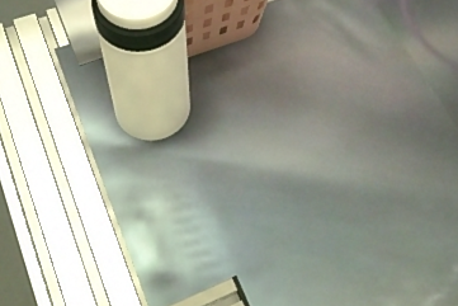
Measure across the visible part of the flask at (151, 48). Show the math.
True span ≈ 6.2 cm
Edge pixels: (101, 51), (186, 47)
Apparent span = √((186 − 101)² + (51 − 47)²) = 85 px
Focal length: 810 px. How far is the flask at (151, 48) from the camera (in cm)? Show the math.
Depth = focal length × true span ÷ apparent span = 810 × 6.2 ÷ 85 = 59.1 cm
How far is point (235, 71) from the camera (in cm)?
74.7
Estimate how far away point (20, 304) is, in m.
1.330
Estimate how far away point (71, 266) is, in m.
0.631
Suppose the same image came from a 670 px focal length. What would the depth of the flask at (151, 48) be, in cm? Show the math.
Depth = focal length × true span ÷ apparent span = 670 × 6.2 ÷ 85 = 48.9 cm
